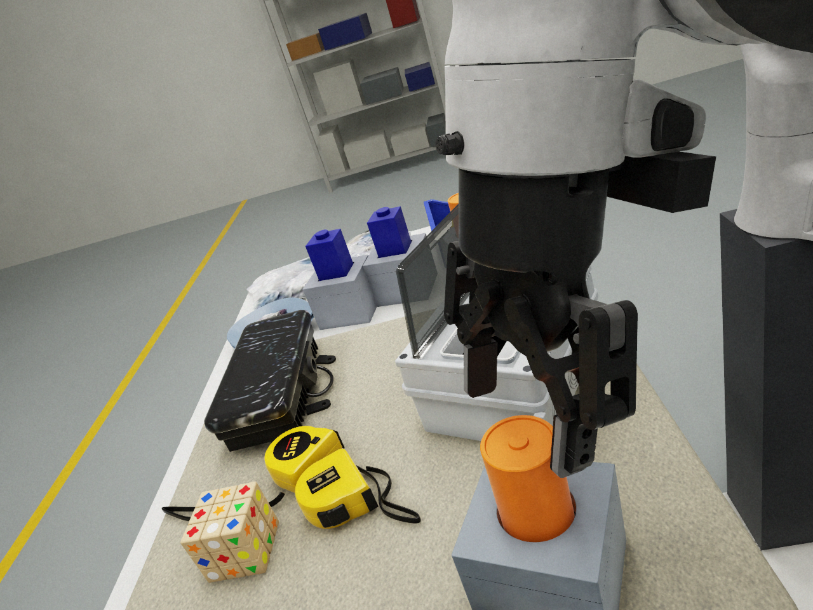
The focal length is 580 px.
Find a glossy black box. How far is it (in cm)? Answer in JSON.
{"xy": [273, 351], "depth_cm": 71.7}
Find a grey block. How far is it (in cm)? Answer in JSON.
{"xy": [331, 311], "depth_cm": 93.9}
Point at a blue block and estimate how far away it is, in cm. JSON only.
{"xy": [394, 239], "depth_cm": 92.6}
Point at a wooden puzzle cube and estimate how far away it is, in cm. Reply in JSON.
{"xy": [216, 526], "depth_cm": 48.9}
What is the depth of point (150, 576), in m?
0.537
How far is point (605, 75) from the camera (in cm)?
24.2
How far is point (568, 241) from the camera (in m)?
0.273
